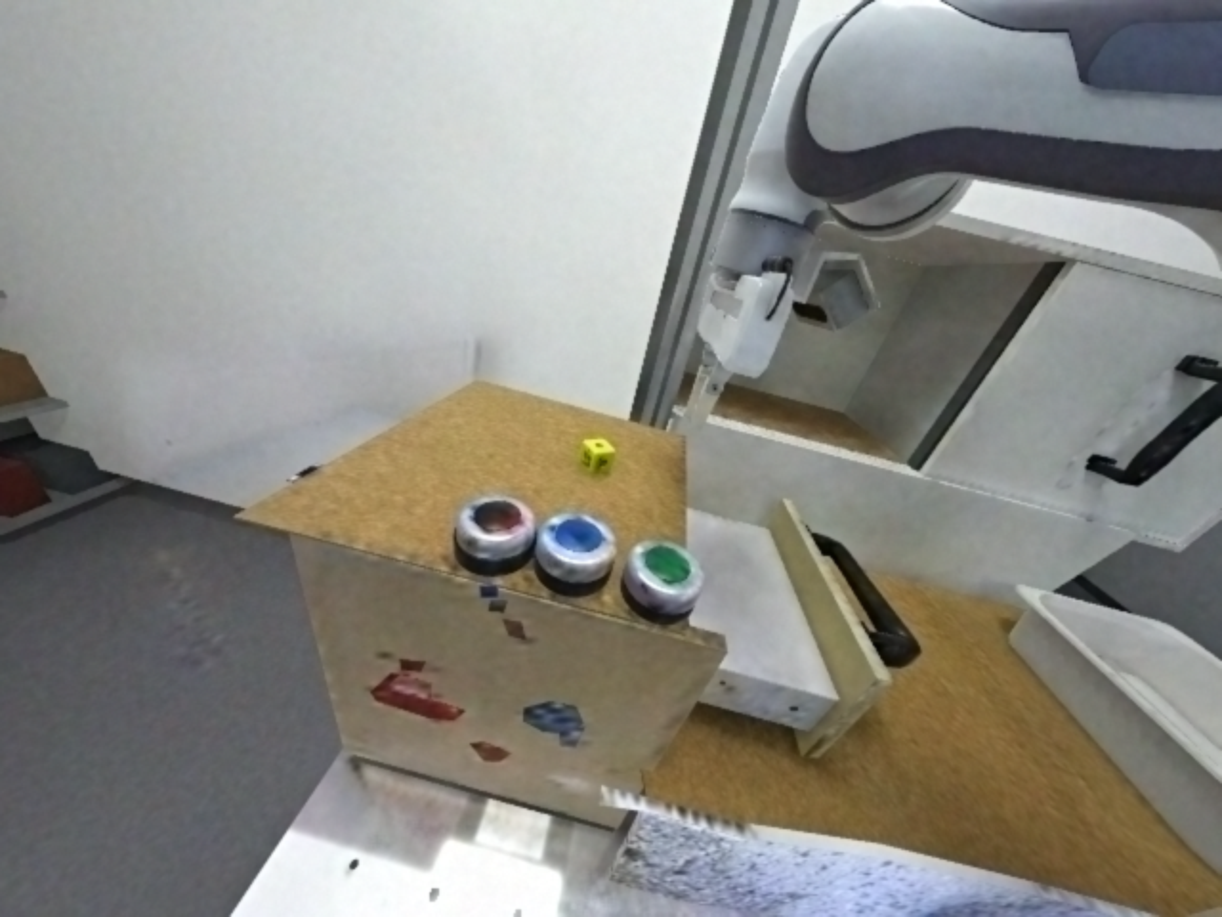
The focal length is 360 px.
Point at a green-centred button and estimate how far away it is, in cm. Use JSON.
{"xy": [661, 600], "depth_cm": 28.9}
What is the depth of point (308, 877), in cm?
41.2
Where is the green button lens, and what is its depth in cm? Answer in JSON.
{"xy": [671, 560], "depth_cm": 31.5}
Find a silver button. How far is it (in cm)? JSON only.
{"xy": [569, 572], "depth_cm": 29.2}
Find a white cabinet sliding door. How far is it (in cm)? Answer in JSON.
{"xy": [1068, 400], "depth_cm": 59.6}
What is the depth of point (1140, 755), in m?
0.498
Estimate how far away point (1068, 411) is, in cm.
60.3
